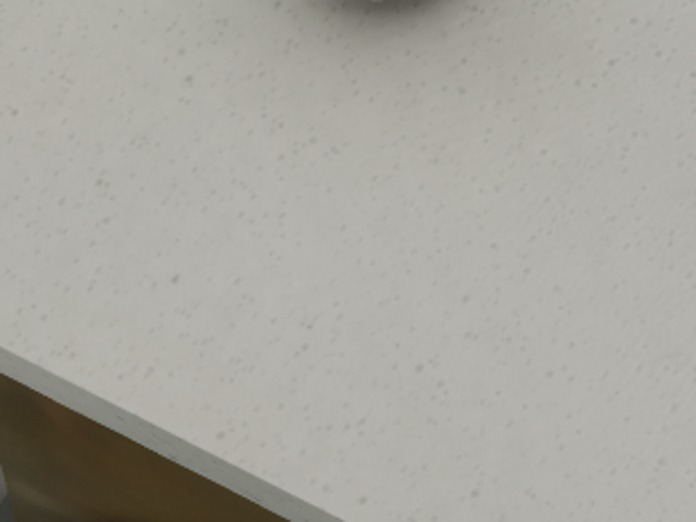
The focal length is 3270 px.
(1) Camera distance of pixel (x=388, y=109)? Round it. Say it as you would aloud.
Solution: one hundred thirty-three centimetres
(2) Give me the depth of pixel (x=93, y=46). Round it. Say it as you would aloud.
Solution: one hundred thirty-six centimetres
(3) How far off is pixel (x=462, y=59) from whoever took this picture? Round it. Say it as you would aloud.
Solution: one hundred thirty-three centimetres
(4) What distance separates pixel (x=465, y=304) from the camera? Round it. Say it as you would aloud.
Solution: one hundred twenty-eight centimetres
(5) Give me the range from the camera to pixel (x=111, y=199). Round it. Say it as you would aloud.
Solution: one hundred thirty-three centimetres
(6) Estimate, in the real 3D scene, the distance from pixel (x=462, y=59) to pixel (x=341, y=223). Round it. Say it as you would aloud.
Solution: nine centimetres
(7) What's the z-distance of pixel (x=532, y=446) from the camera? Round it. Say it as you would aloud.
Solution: one hundred twenty-four centimetres
